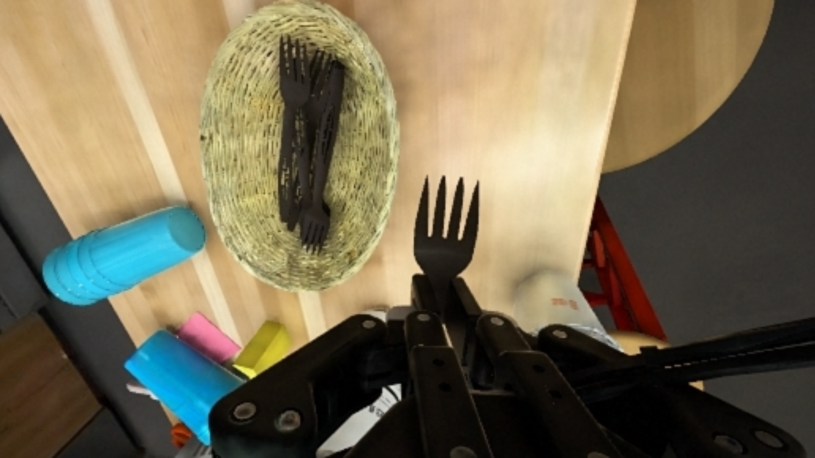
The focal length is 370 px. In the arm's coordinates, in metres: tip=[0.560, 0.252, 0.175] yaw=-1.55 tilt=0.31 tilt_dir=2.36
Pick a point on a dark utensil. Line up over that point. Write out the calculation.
Dark utensil: pixel (305, 172)
Going straight down, the gripper lands at: (455, 170)
Gap right in the image ≈ -0.125 m
Gap up in the image ≈ -0.010 m
Image right, in the arm's axes = (cos(yaw), sin(yaw)) = (cos(-1.55), sin(-1.55)) = (0.021, -1.000)
Image up, in the arm's axes = (-sin(yaw), cos(yaw)) = (1.000, 0.021)
Move = gap right × image right + gap up × image up = -0.125 × (0.021, -1.000) + (-0.010) × (1.000, 0.021) = (-0.013, 0.125) m
Target = tip + move = (0.560, 0.252) + (-0.013, 0.125) = (0.547, 0.377) m
Length of the move = √((-0.013)² + 0.125²) = 0.126 m
Lined up to begin with (within 0.02 m)? 0.126 ≥ 0.02, so no
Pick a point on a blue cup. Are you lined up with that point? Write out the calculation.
Blue cup: pixel (169, 239)
Going straight down, the gripper lands at: (455, 170)
Gap right in the image ≈ -0.261 m
Gap up in the image ≈ -0.087 m
Image right, in the arm's axes = (cos(yaw), sin(yaw)) = (cos(-1.55), sin(-1.55)) = (0.021, -1.000)
Image up, in the arm's axes = (-sin(yaw), cos(yaw)) = (1.000, 0.021)
Move = gap right × image right + gap up × image up = -0.261 × (0.021, -1.000) + (-0.087) × (1.000, 0.021) = (-0.092, 0.259) m
Target = tip + move = (0.560, 0.252) + (-0.092, 0.259) = (0.468, 0.511) m
Length of the move = √((-0.092)² + 0.259²) = 0.275 m
Lined up (within 0.02 m)? 0.275 ≥ 0.02, so no
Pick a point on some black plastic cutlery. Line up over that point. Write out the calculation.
Black plastic cutlery: pixel (315, 213)
Going straight down, the gripper lands at: (455, 170)
Gap right in the image ≈ -0.120 m
Gap up in the image ≈ -0.051 m
Image right, in the arm's axes = (cos(yaw), sin(yaw)) = (cos(-1.55), sin(-1.55)) = (0.021, -1.000)
Image up, in the arm's axes = (-sin(yaw), cos(yaw)) = (1.000, 0.021)
Move = gap right × image right + gap up × image up = -0.120 × (0.021, -1.000) + (-0.051) × (1.000, 0.021) = (-0.054, 0.119) m
Target = tip + move = (0.560, 0.252) + (-0.054, 0.119) = (0.506, 0.371) m
Length of the move = √((-0.054)² + 0.119²) = 0.131 m
Lined up to begin with (within 0.02 m)? 0.131 ≥ 0.02, so no
